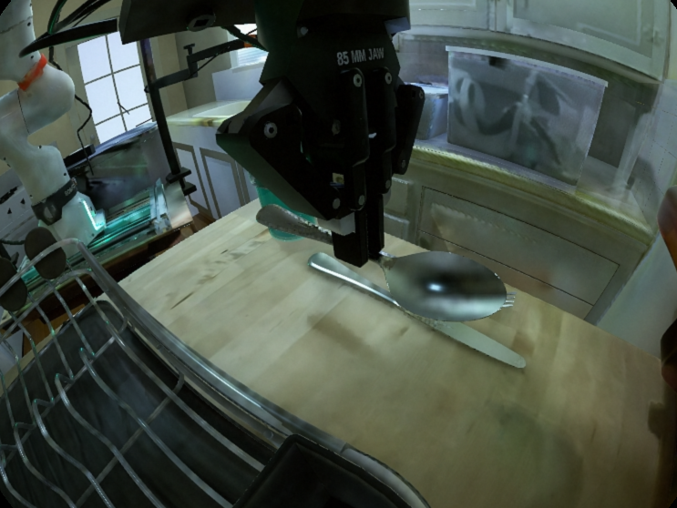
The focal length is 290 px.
Input: how far away is the spoon located at [465, 293] from the camera in this shot
a) 0.31 m
b) 0.14 m
Output: b) 0.14 m
Input: the depth at the storage box lid located at [599, 81]?
a) 0.33 m
b) 0.18 m
Output: a) 0.33 m
Input: Quick sanity check: the spot at pixel [538, 128] more than 0.3 m out from the camera?
a) Yes
b) No
Output: a) Yes
Input: depth from camera for the translucent storage box located at [508, 92]
a) 0.25 m
b) 0.50 m
Output: b) 0.50 m
Input: Is the spot at pixel [165, 390] further back in the scene than the spot at pixel [56, 257]?
a) Yes
b) No
Output: b) No
Input: is the spot at pixel [311, 471] further away than 0.1 m from cam
a) Yes
b) No
Output: b) No
Input: How far away does the spot at pixel [279, 137] sit from the point where this was shot?
a) 0.25 m
b) 0.15 m
c) 0.05 m
d) 0.09 m
Output: d) 0.09 m
Input: Is the spot at pixel [601, 86] set back farther from the camera than the spot at pixel [222, 474]?
a) Yes
b) No
Output: a) Yes
